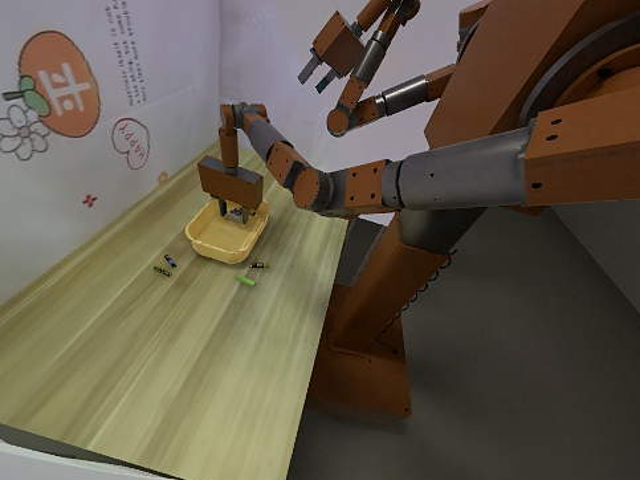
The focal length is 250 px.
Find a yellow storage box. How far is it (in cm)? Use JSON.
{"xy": [221, 240], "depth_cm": 71.9}
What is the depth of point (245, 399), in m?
0.484
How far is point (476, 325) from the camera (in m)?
1.719
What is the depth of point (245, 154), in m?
1.044
